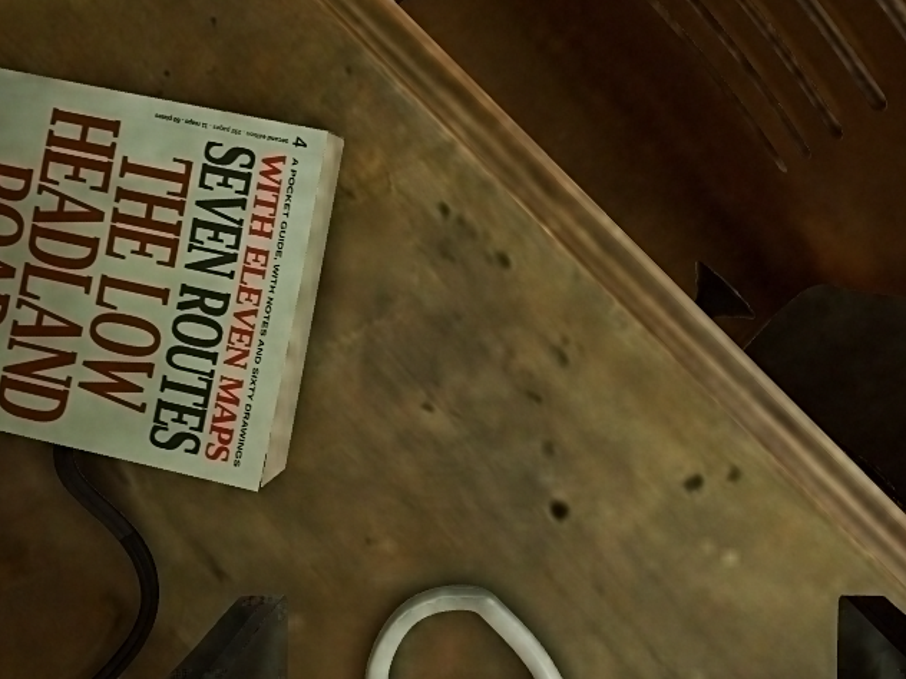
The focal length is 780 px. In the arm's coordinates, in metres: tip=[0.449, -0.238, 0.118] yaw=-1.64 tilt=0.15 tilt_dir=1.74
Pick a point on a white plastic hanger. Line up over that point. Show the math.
White plastic hanger: at (377, 663)
Going straight down, the gripper lands at: (585, 457)
Gap right in the image ≈ -0.062 m
Gap up in the image ≈ -0.063 m
Image right, in the arm's axes = (cos(yaw), sin(yaw)) = (cos(-1.64), sin(-1.64)) = (-0.069, -0.998)
Image up, in the arm's axes = (-sin(yaw), cos(yaw)) = (0.998, -0.069)
Move = gap right * image right + gap up * image up = -0.062 * (-0.069, -0.998) + (-0.063) * (0.998, -0.069) = (-0.059, 0.066) m
Target = tip + move = (0.449, -0.238) + (-0.059, 0.066) = (0.390, -0.172) m
Distance to move = sqrt((-0.059)^2 + 0.066^2) = 0.089 m
Already lined up (within 0.02 m)? 0.089 >= 0.02, so no
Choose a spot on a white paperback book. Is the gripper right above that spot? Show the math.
White paperback book: at (78, 323)
Going straight down, the gripper lands at: (585, 457)
Gap right in the image ≈ -0.149 m
Gap up in the image ≈ 0.040 m
Image right, in the arm's axes = (cos(yaw), sin(yaw)) = (cos(-1.64), sin(-1.64)) = (-0.069, -0.998)
Image up, in the arm's axes = (-sin(yaw), cos(yaw)) = (0.998, -0.069)
Move = gap right * image right + gap up * image up = -0.149 * (-0.069, -0.998) + 0.040 * (0.998, -0.069) = (0.050, 0.146) m
Target = tip + move = (0.449, -0.238) + (0.050, 0.146) = (0.499, -0.092) m
Distance to move = sqrt(0.050^2 + 0.146^2) = 0.154 m
Lined up (within 0.02 m)? 0.154 >= 0.02, so no
